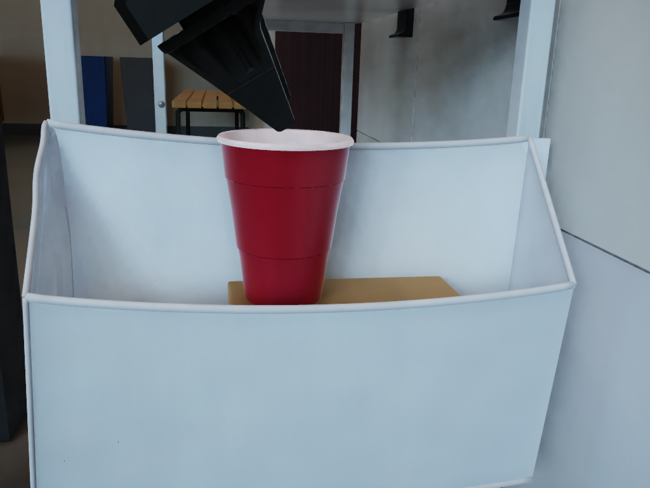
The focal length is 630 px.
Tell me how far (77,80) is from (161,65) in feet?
2.478

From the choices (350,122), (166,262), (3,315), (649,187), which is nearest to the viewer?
(649,187)

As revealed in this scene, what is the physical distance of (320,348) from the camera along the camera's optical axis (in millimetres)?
418

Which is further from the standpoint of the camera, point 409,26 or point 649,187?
point 409,26

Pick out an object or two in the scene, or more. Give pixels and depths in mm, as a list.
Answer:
- cup [274,237]: 414 mm

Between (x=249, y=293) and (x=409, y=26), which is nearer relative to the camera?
(x=249, y=293)

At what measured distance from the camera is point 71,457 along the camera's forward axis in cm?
42.4

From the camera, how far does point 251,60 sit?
313mm

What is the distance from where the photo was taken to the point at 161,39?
114.6 centimetres

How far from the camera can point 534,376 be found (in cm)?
46.4

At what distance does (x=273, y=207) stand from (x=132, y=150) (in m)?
0.129

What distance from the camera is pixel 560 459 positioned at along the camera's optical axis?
0.532m

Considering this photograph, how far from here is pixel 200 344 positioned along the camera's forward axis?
40.4 centimetres

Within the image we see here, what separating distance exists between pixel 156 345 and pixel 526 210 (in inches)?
12.17

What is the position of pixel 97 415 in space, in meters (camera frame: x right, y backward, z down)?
(-0.151, -0.415, 0.113)

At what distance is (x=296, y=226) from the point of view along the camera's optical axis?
0.413 m

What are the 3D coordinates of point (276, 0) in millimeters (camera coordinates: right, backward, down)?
(-65, -838, -325)

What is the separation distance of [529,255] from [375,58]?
0.712m
